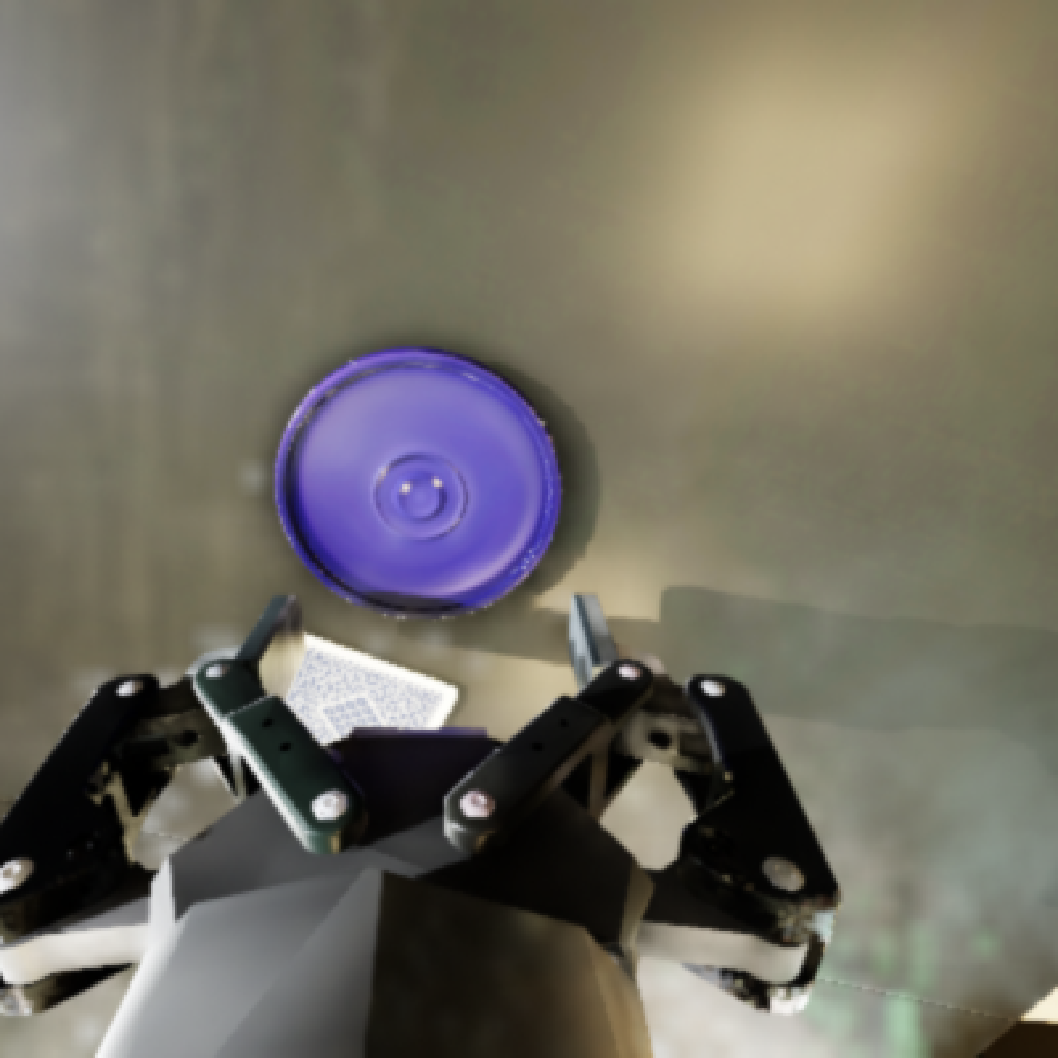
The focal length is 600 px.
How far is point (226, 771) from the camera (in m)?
0.146
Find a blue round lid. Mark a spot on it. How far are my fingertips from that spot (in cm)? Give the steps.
Where the fingertips would meet: pixel (438, 601), depth ≈ 20.4 cm
Blue round lid: pixel (472, 464), depth ≈ 18.2 cm
Forward = object depth - fingertip depth = 18.2 - 20.4 = -2.2 cm
Right of the fingertips ≈ 1.1 cm
Down from the fingertips ≈ -4.4 cm
Total distance = √(forward² + right² + down²) = √((-2.2)² + 1.1² + (-4.4)²) = 5.0 cm
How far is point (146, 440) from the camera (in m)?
0.185
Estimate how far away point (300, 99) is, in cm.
15.0
